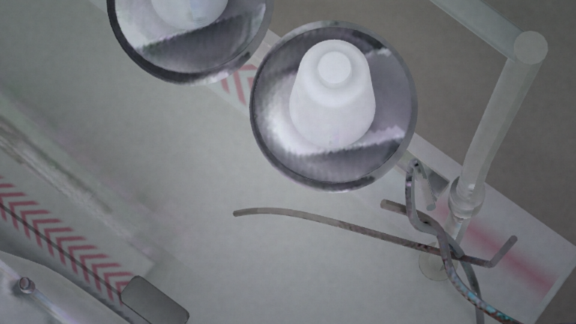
For the thread cone at 319,87 and the surface at 481,257, whose distance to the camera is larger? Answer: The surface at 481,257.
If you stretched a string from the thread cone at 319,87 straight to the surface at 34,289, how long would it be? Answer: It's about 0.29 meters.
Please determine how far apart the surface at 16,232 and the surface at 481,257 are. Answer: My estimate is 0.37 meters.
Figure out whether the surface at 34,289 or the surface at 7,81 is nearer the camera. Answer: It's the surface at 34,289.
How far does the surface at 129,235 lie from the point of view of this shot? Answer: Approximately 1.72 meters.
